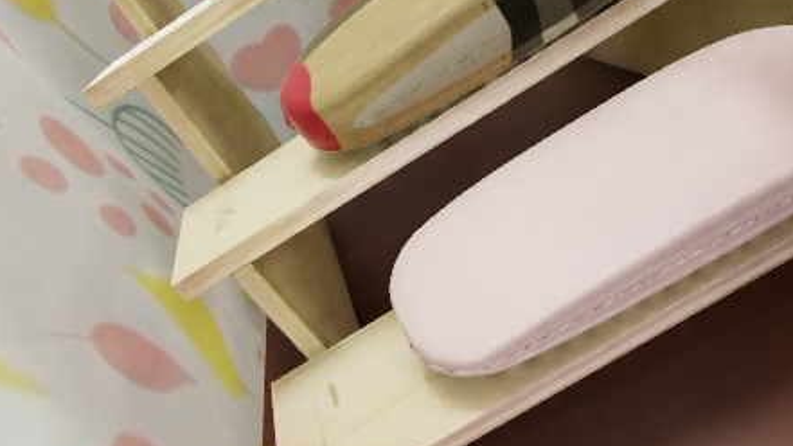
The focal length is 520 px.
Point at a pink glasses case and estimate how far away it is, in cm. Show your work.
Position in the image: (504, 240)
Edges: (602, 104), (696, 269)
Apparent span = sqrt((696 - 602)^2 + (269 - 104)^2) = 190 px
True span: about 6.0 cm
Depth = focal length * true span / apparent span = 520 * 6.0 / 190 = 16.4 cm
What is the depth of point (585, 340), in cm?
15.9
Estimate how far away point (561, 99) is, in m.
0.378
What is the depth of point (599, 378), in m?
0.208
